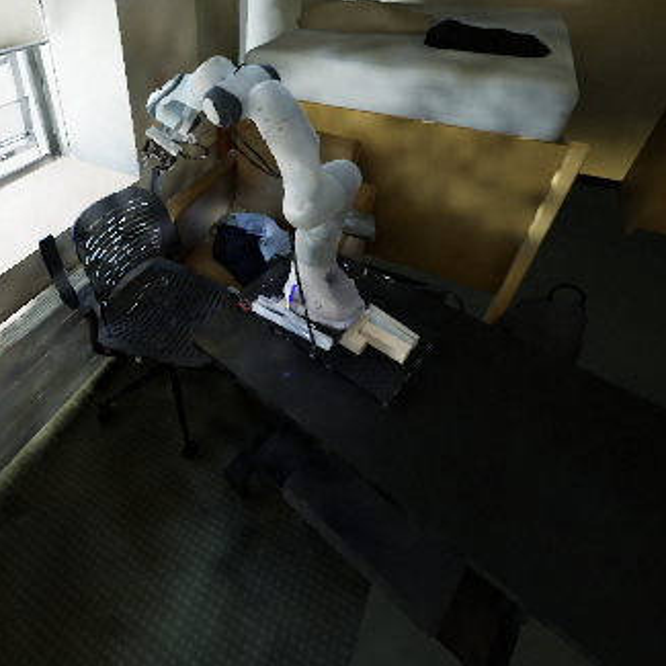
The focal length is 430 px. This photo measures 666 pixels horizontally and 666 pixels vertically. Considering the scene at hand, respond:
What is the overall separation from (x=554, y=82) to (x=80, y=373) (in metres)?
2.12

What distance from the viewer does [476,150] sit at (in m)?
1.83

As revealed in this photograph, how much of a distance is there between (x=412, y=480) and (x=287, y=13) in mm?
2852

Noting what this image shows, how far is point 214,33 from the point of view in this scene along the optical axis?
2245 millimetres

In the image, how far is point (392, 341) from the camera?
1208mm

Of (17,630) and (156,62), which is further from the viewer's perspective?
(156,62)

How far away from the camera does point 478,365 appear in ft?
4.18

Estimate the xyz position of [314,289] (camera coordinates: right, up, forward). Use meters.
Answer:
(-0.074, 0.134, 1.148)

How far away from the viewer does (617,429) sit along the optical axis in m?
1.23

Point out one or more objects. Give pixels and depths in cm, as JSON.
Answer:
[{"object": "black office chair", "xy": [156, 320], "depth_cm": 154.6}, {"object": "dark navy garment", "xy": [238, 259], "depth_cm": 176.1}]

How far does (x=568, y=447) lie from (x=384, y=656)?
83.7cm

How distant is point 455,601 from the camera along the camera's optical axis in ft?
5.14

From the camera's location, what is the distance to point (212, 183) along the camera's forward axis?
5.911ft

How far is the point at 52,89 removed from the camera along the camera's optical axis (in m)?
1.40

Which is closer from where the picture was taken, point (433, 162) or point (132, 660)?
point (132, 660)

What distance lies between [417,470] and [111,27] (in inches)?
64.12

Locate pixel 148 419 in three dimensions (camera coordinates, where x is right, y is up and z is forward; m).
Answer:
(-0.804, -0.334, 1.774)
